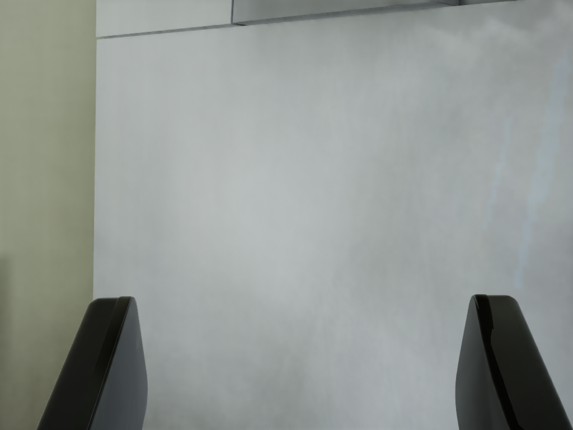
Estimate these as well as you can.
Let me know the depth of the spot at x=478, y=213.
32.0 cm.

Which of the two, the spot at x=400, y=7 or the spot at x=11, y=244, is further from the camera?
The spot at x=11, y=244.

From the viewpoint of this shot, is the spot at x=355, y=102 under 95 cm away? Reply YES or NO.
YES.

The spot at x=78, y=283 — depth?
91.5 cm.

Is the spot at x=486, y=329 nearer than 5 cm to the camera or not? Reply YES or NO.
NO.

